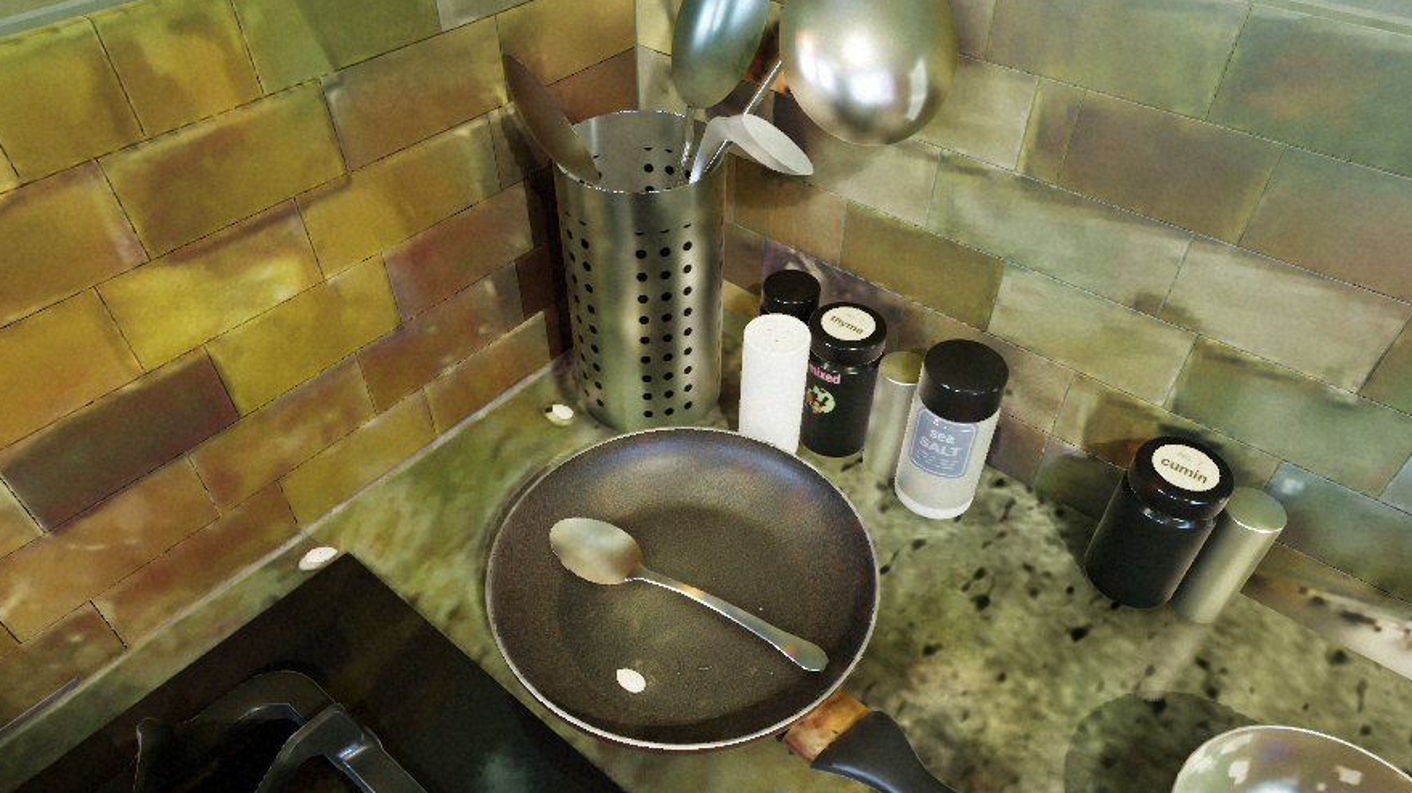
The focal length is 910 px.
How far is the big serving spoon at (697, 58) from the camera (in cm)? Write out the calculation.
Actual size ≈ 4.3 cm
Edges: (671, 50), (743, 74)
Apparent size = √((743 − 671)² + (74 − 50)²) = 76 px
Distance from the camera = focal length × actual size / apparent size = 910 × 4.3 / 76 = 51.5 cm
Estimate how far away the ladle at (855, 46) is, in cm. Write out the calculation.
Actual size ≈ 8.5 cm
Edges: (780, 17), (952, 84)
Apparent size = √((952 − 780)² + (84 − 17)²) = 185 px
Distance from the camera = focal length × actual size / apparent size = 910 × 8.5 / 185 = 41.8 cm
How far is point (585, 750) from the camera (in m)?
0.436
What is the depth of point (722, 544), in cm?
51.8
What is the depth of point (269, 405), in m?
0.473
